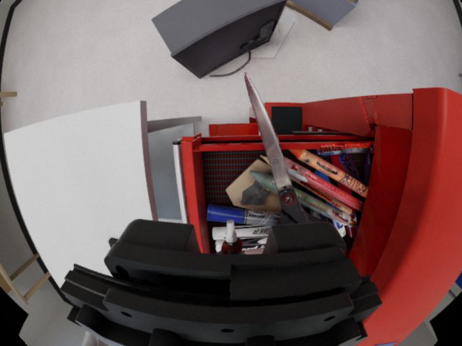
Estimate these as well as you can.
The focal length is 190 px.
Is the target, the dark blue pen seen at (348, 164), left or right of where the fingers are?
Right
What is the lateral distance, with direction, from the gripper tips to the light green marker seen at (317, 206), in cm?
8.7 cm right
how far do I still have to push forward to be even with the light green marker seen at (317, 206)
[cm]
4.0 cm
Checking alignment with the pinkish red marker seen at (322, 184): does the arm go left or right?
Right
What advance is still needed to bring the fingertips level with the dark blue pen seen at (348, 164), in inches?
1.7 in
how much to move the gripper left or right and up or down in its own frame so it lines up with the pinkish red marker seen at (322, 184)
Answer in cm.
8.9 cm right, then 4.4 cm up
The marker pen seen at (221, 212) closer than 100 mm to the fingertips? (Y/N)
Y
